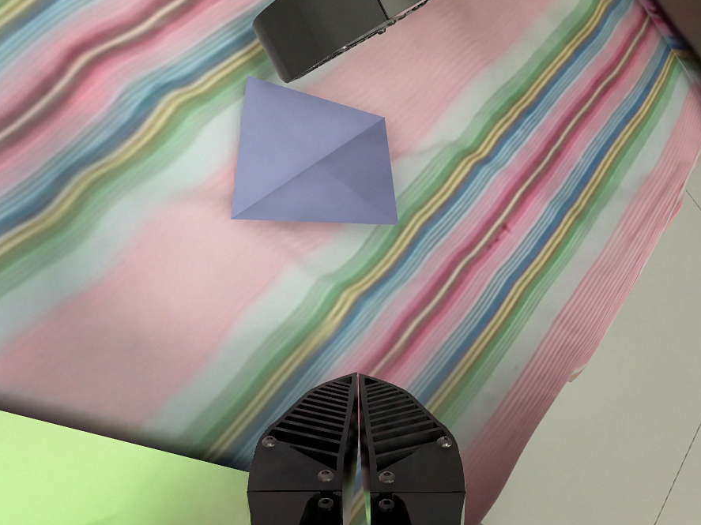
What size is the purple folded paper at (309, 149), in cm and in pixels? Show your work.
Actual size ≈ 7.0 cm
Opposite edges: (238, 147), (389, 153)
Size in the image = sqrt((389 - 238)^2 + (153 - 147)^2) = 151 px
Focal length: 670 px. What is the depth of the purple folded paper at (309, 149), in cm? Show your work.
Distance = focal length * actual size / size in the image = 670 * 7.0 / 151 = 31.1 cm
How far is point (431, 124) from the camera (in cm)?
34.0
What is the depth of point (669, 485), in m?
1.020
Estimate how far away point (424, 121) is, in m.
0.339
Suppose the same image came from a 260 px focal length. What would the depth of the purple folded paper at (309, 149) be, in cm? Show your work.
Distance = focal length * actual size / size in the image = 260 * 7.0 / 151 = 12.1 cm
